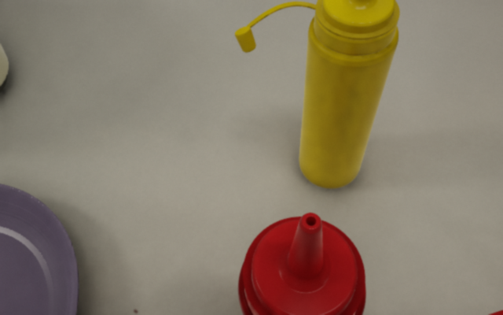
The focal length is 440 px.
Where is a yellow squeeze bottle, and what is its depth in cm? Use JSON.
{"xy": [354, 80], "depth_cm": 23.3}
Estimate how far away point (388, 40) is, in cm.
22.2
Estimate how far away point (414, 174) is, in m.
0.338
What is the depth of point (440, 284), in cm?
29.2
